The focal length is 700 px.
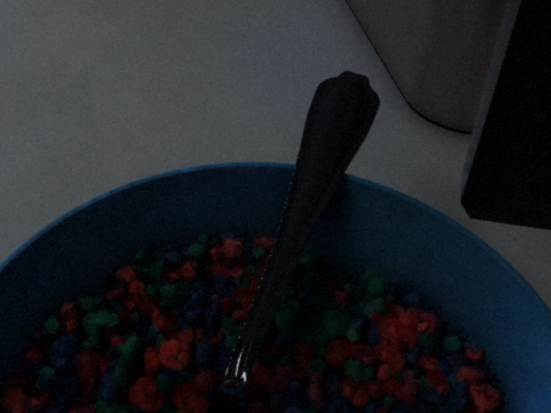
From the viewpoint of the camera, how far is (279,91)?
0.38 m

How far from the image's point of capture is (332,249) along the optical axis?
248 millimetres

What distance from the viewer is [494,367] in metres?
0.21

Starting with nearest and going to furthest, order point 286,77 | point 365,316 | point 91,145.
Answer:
point 365,316 < point 91,145 < point 286,77

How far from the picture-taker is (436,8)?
0.32 m

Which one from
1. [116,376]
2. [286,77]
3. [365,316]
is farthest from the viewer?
[286,77]

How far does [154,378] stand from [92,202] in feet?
0.20

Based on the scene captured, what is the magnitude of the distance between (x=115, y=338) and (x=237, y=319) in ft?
0.14

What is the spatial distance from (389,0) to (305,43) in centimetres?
5.8

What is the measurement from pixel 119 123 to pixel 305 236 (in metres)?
0.17

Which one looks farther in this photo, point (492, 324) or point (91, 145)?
point (91, 145)

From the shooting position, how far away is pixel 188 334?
23.1cm

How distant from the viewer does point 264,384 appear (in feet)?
0.74

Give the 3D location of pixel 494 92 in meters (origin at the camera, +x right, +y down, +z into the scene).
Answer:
(0.024, -0.013, 0.080)

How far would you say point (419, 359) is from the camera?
0.735 feet

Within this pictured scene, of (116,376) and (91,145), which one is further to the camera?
(91,145)

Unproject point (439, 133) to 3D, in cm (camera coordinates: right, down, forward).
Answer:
(8.0, -3.6, 35.4)

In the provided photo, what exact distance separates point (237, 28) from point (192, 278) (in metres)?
0.22

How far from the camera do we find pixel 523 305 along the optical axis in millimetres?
208

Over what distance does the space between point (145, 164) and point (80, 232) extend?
4.46 inches

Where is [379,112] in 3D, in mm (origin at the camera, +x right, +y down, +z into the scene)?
(53, -48, 365)

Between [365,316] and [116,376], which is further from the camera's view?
[365,316]

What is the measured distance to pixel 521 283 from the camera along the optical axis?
0.21 m
